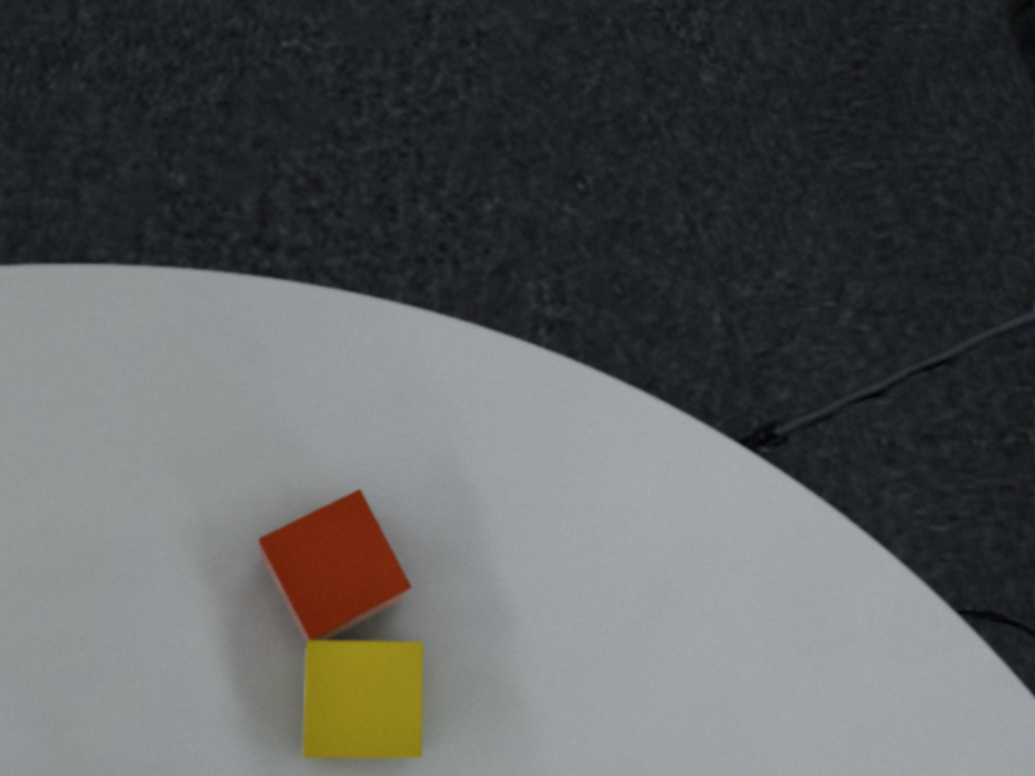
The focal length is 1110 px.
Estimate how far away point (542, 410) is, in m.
0.57
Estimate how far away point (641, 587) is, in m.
0.56
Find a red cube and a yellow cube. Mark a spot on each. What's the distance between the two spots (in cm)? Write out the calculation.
Red cube: pixel (326, 559), depth ≈ 48.1 cm
Yellow cube: pixel (377, 679), depth ≈ 47.6 cm
Difference in the image plane ≈ 5.6 cm
Depth difference = 48.1 − 47.6 = 0.5 cm
Straight-line distance = √(difference in the image plane² + depth difference²) = √(5.6² + 0.5²) = 5.6 cm
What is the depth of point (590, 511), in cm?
56.2
